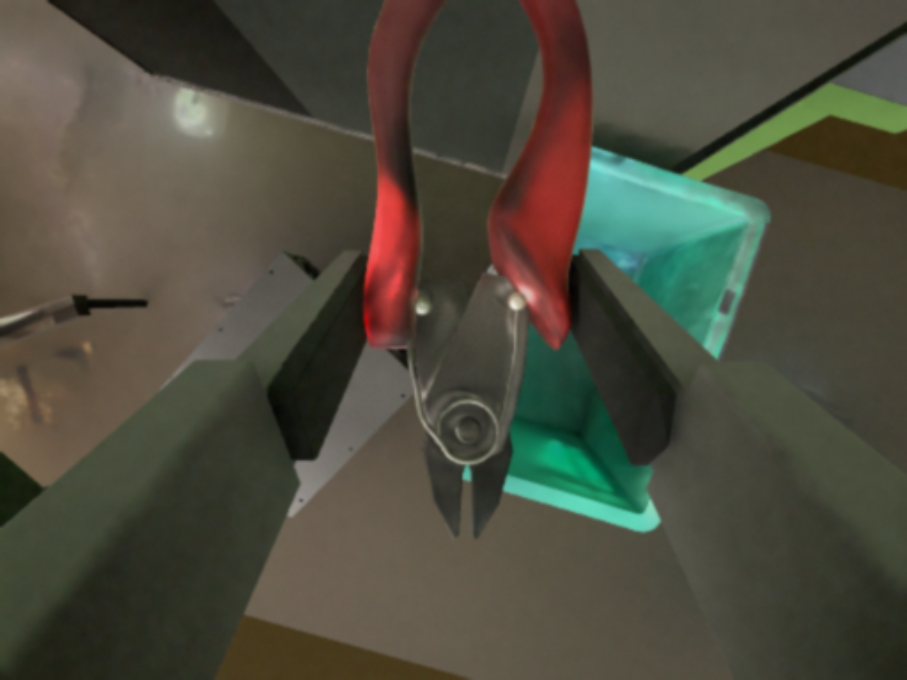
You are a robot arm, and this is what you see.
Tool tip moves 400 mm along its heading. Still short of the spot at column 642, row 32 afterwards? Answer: no
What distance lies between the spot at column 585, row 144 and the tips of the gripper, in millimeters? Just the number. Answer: 35
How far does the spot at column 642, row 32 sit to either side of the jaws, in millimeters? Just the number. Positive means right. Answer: 109
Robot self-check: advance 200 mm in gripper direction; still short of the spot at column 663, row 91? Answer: yes
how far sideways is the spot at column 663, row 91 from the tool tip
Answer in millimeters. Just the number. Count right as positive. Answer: 148
